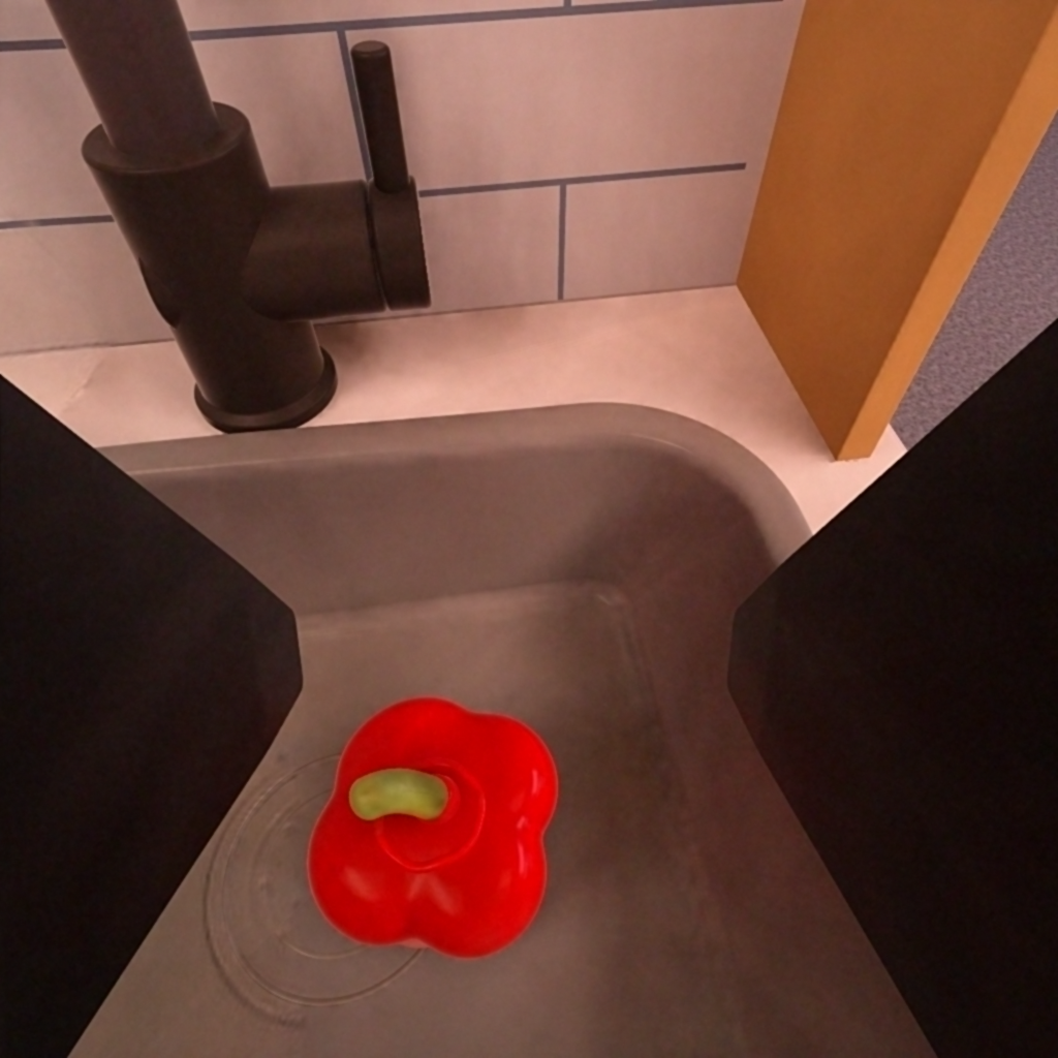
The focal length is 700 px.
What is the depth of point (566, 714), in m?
0.198
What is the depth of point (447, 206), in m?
0.183
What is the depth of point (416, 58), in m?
0.156
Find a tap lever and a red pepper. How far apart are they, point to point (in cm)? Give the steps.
Tap lever: at (403, 240), depth ≈ 14.8 cm
Red pepper: at (460, 831), depth ≈ 12.5 cm
Gap in the image plane ≈ 11.7 cm
Depth gap = 14.8 - 12.5 = 2.3 cm
Straight-line distance = √(gap in the image plane² + depth gap²) = √(11.7² + 2.3²) = 11.9 cm
